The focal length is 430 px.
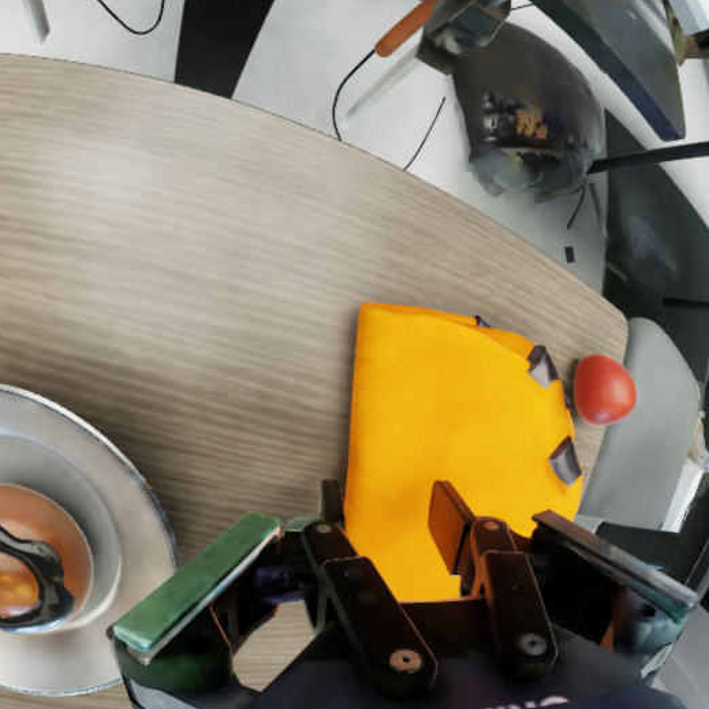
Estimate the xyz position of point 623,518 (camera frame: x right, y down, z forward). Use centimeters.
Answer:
(53.6, 30.1, 67.7)

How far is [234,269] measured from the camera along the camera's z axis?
0.147 meters

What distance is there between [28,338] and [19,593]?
8.9 cm

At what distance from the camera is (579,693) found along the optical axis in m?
0.054

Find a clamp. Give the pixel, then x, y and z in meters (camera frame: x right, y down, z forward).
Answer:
[480,15], at (0.068, -0.170, 0.162)

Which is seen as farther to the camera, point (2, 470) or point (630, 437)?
point (630, 437)

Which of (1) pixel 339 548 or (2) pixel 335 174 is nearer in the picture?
(1) pixel 339 548

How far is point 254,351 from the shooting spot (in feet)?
0.503

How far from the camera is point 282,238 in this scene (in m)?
0.153

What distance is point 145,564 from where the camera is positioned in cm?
12.9

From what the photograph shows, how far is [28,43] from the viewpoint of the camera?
1.806 ft

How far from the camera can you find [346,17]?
0.841 metres

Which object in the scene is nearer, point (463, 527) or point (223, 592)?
point (223, 592)

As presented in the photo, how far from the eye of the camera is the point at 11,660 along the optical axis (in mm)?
102

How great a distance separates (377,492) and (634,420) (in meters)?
0.684

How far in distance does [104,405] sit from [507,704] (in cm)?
14.7

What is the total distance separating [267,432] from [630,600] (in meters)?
0.134

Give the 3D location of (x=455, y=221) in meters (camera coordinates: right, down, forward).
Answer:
(0.047, -0.061, 0.187)

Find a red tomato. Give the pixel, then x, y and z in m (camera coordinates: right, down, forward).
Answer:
(614,400), at (0.144, 0.022, 0.205)
